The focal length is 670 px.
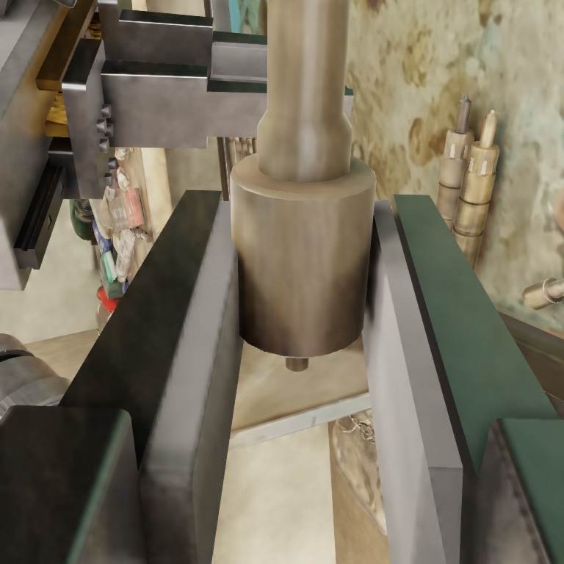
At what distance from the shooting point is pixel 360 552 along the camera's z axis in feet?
4.614

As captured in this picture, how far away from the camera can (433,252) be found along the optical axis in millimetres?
63

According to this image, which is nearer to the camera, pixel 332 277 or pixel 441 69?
pixel 332 277

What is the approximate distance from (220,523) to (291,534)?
180 millimetres

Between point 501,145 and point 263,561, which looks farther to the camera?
point 263,561

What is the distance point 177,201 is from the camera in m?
1.167

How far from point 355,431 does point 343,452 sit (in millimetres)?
77

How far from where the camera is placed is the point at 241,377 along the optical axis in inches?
37.02

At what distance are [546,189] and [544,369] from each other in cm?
9.4

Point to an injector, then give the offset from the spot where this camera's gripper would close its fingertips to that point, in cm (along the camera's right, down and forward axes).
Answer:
(465, 236), offset (10.5, -2.3, 31.5)

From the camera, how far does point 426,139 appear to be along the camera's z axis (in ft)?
1.426

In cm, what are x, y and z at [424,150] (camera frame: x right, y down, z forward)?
(9.3, -8.6, 43.9)

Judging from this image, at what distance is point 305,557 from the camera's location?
59.06 inches

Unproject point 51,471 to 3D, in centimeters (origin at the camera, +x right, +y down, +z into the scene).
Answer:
(-1.1, 0.9, 3.2)

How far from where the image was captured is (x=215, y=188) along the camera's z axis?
1.190 metres

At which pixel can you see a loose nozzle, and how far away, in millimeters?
[292,249], 60 millimeters

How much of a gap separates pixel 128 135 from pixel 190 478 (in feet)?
0.581

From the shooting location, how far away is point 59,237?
1.100 meters

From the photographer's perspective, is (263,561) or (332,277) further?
(263,561)
